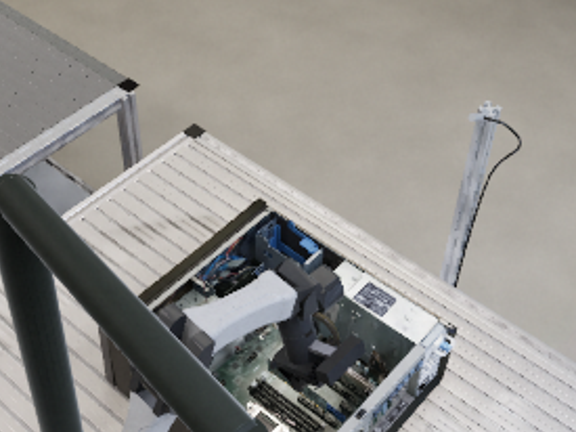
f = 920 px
Input: At what distance from the camera does point (137, 183) appear? Reply in plain English.
Output: Point (137, 183) has a depth from the camera of 2.07 m.
Input: point (42, 32) vs point (308, 149), which is further away
Reply in plain English.
Output: Of point (42, 32) and point (308, 149), the more remote from the camera is point (308, 149).
Input: Can you tell how far point (231, 212) is from the camera? Reply in plain English.
Output: The image puts point (231, 212) at a depth of 2.02 m.
